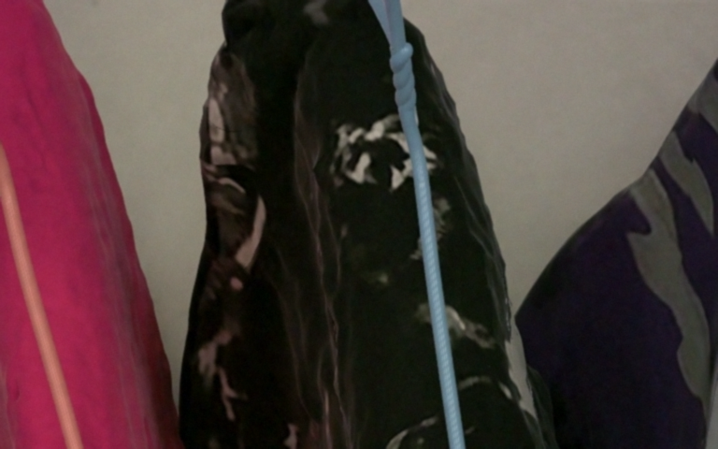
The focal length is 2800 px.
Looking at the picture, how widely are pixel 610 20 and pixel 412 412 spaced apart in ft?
1.42

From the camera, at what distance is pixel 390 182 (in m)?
0.88

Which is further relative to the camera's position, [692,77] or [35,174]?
[692,77]

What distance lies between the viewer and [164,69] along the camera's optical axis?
1.23 m

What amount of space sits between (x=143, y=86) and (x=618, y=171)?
8.33 inches

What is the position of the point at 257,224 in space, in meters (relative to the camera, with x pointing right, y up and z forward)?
(-0.036, 0.000, 1.004)

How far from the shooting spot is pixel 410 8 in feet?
4.07

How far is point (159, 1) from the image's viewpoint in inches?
49.25

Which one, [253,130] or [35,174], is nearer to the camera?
[35,174]

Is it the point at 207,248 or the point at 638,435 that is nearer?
the point at 638,435

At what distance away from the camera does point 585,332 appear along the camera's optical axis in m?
1.01

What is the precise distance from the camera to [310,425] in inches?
39.40

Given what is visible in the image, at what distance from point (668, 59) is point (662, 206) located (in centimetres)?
23.7

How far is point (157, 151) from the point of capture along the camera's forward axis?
1.21 m

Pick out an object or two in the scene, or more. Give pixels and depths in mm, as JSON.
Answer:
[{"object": "pink hanger", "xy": [70, 435], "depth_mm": 741}, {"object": "blue hanger", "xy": [398, 64], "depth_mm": 727}]

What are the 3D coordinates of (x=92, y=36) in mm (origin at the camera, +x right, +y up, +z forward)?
(-119, 84, 1243)

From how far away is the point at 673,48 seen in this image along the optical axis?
1223 mm

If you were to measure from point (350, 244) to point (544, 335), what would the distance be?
17.3 centimetres
